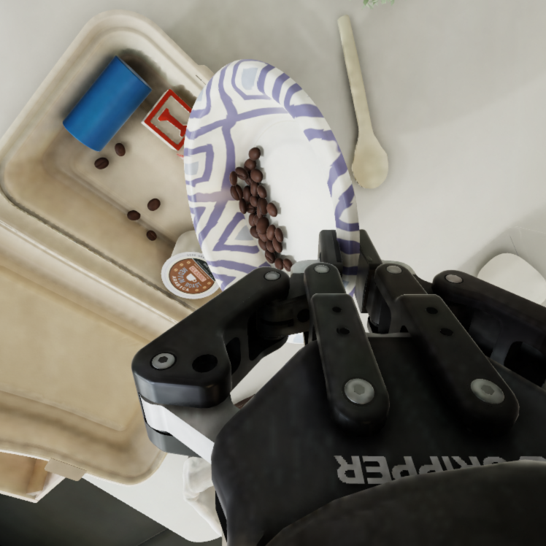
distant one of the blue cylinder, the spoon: spoon
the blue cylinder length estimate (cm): 6
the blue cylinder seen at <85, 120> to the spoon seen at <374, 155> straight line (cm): 25
